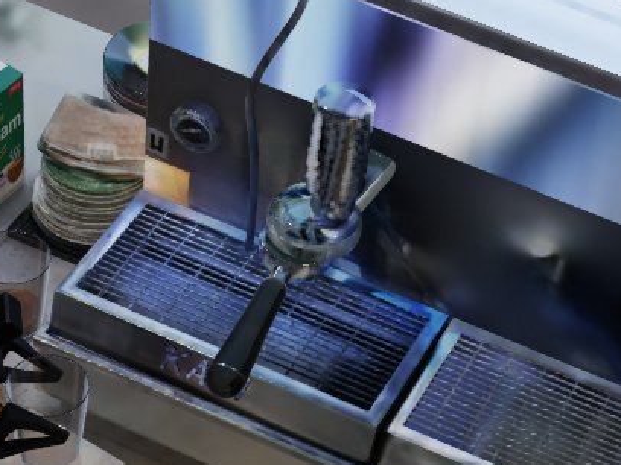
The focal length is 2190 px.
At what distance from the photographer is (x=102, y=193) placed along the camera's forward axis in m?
2.34

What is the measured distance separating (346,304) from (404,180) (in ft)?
0.50

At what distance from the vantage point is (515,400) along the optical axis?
6.975 feet

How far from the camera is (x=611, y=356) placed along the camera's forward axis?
2080 millimetres

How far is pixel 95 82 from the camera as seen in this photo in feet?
8.52

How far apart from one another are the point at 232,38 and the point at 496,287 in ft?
1.14

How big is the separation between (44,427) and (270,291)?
25.0 centimetres

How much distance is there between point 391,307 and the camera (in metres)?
2.17

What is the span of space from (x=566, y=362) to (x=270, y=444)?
29.8 cm

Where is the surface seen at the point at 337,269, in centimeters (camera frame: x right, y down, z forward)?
(2.6, 3.7, 217.3)

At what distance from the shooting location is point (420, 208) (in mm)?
2076

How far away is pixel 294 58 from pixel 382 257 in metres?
0.23

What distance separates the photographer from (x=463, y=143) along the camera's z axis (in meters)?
2.00

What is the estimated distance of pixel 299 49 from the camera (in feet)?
6.63

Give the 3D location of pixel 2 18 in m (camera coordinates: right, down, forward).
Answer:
(-0.368, -0.256, 2.665)

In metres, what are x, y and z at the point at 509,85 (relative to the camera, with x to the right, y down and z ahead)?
(0.175, -0.130, 1.929)

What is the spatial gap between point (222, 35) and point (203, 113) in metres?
0.09

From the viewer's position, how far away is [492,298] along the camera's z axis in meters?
2.11
